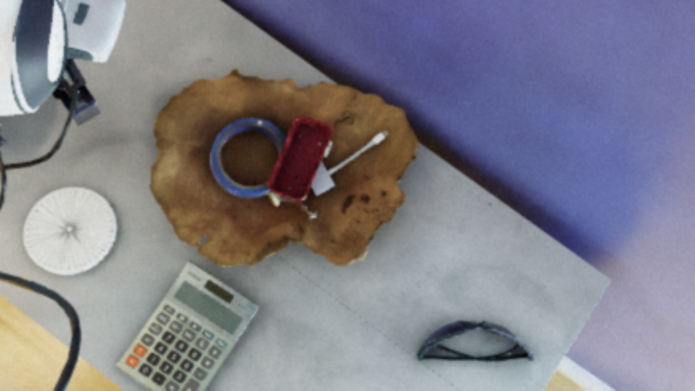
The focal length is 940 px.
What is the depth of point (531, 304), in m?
1.16
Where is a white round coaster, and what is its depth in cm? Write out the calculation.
Pixel: (88, 223)
Edges: (23, 231), (115, 231)
Size in pixels = 115 − 23 = 92 px
Physical size ≈ 10.4 cm
Distance = focal length × physical size ÷ size in pixels = 940 × 10.4 ÷ 92 = 106.3 cm
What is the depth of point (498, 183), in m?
1.24
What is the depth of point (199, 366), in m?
1.07
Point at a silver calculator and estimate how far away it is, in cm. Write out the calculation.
Pixel: (177, 363)
Edges: (153, 313), (224, 362)
Size in pixels = √((224 − 153)² + (362 − 313)²) = 86 px
Physical size ≈ 9.9 cm
Distance = focal length × physical size ÷ size in pixels = 940 × 9.9 ÷ 86 = 108.2 cm
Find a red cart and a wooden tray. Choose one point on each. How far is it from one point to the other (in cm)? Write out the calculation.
Red cart: at (310, 150), depth ≈ 114.5 cm
Wooden tray: at (223, 223), depth ≈ 110.8 cm
Difference in the image plane ≈ 12.9 cm
Depth difference = 114.5 − 110.8 = 3.7 cm
Total distance = √(difference in the image plane² + depth difference²) = √(12.9² + 3.7²) = 13.4 cm
